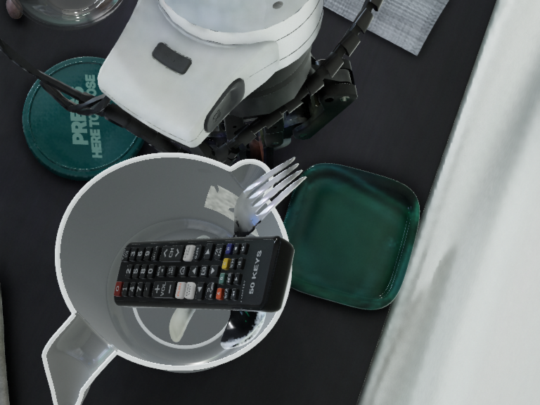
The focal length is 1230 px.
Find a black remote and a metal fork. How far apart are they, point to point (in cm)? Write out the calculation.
Black remote: at (233, 268), depth: about 70.5 cm
Metal fork: at (243, 215), depth: about 71.8 cm
Offset across the image: about 3.1 cm
Depth offset = 71.8 - 70.5 = 1.3 cm
Distance = sqrt(offset across the image^2 + depth offset^2) = sqrt(3.1^2 + 1.3^2) = 3.4 cm
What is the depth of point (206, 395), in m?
0.80
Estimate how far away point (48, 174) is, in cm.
84.0
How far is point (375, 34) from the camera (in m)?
0.87
